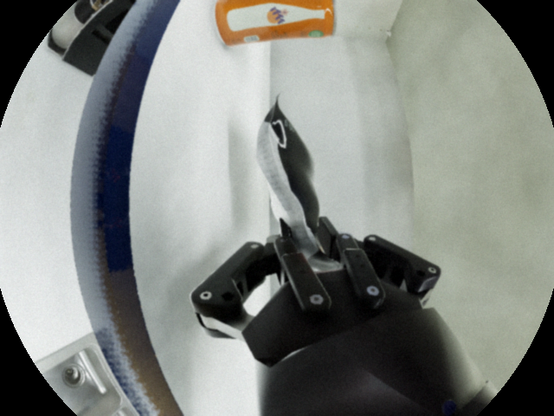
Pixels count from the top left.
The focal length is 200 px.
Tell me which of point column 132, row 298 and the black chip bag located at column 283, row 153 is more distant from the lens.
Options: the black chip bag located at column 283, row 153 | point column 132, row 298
the black chip bag located at column 283, row 153
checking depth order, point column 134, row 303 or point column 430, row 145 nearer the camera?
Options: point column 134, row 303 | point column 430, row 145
point column 134, row 303
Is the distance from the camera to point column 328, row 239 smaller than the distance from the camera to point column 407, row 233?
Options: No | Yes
Yes
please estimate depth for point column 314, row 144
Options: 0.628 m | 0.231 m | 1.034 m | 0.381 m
0.381 m
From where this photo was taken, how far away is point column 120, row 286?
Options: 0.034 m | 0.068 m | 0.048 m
0.068 m
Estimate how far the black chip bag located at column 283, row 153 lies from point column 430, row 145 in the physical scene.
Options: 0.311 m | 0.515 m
0.311 m
